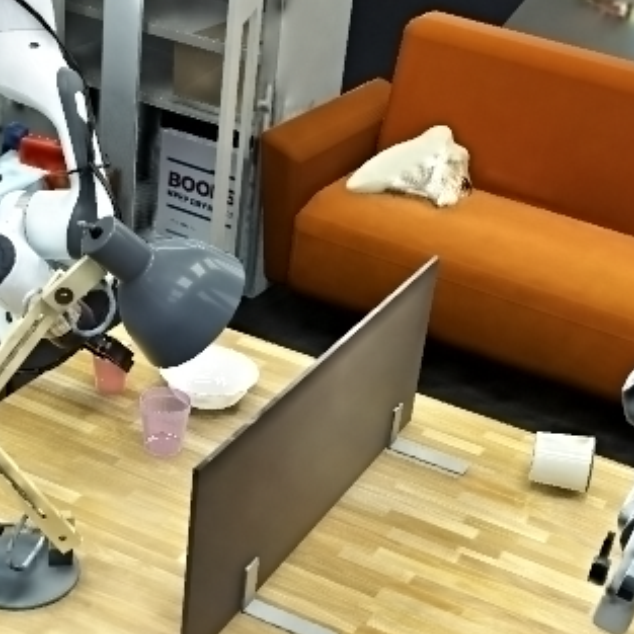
[INFO] the white mug at [564, 460] / the dark wooden divider board at [351, 381] distance: 0.4 m.
[INFO] the desk lamp at [171, 286] distance from lens: 1.4 m.
[INFO] the dark wooden divider board at [351, 381] camera distance: 1.8 m.
